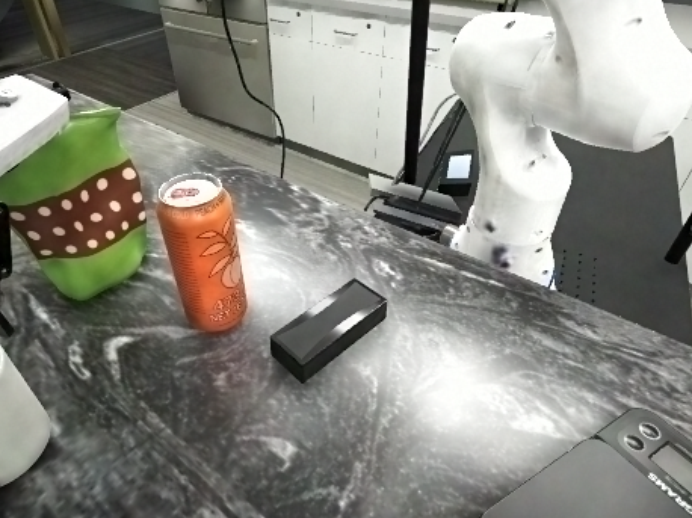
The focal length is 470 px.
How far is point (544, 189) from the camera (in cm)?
55.3
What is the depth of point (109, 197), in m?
0.504
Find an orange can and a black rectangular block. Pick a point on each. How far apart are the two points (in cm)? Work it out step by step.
Orange can: at (197, 246), depth ≈ 40.1 cm
Black rectangular block: at (337, 317), depth ≈ 45.1 cm
Offset in the image plane ≈ 14.2 cm
Depth offset = 45.1 - 40.1 = 5.0 cm
Straight-line distance = sqrt(offset in the image plane^2 + depth offset^2) = sqrt(14.2^2 + 5.0^2) = 15.1 cm
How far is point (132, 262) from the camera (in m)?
0.543
